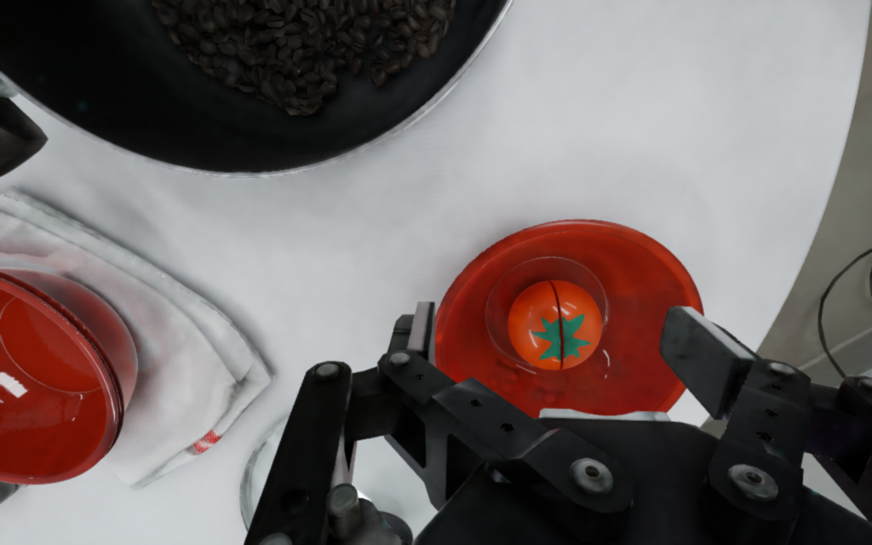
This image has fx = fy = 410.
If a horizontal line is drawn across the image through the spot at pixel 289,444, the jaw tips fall above it.
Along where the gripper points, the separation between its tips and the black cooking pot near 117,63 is 8.5 cm.
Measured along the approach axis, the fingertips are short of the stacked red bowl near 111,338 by 7.6 cm.
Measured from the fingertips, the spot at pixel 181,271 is 26.1 cm away.
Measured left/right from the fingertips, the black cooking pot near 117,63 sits 21.6 cm to the left.
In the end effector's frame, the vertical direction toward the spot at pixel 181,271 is down.
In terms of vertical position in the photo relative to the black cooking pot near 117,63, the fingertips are further down.
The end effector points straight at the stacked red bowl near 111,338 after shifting 26.0 cm to the left and 6.5 cm down.
